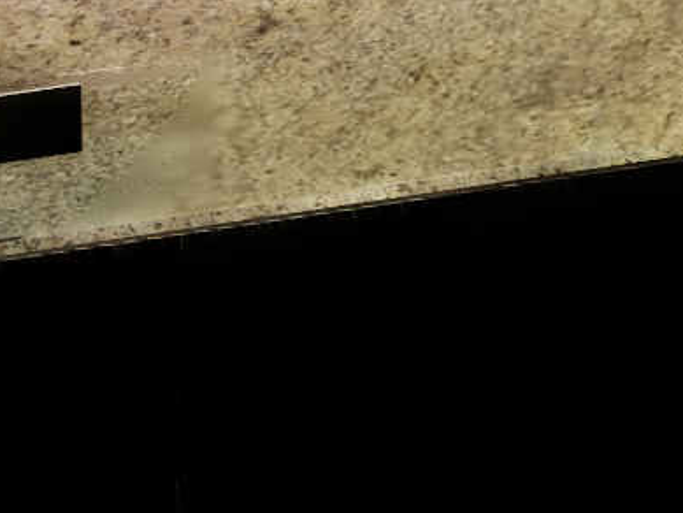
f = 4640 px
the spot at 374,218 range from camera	452 centimetres
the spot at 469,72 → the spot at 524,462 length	81 centimetres
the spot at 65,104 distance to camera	423 centimetres
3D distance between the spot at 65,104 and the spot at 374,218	41 centimetres
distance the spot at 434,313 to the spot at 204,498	40 centimetres
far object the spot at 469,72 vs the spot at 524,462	the spot at 524,462
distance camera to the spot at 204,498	495 centimetres
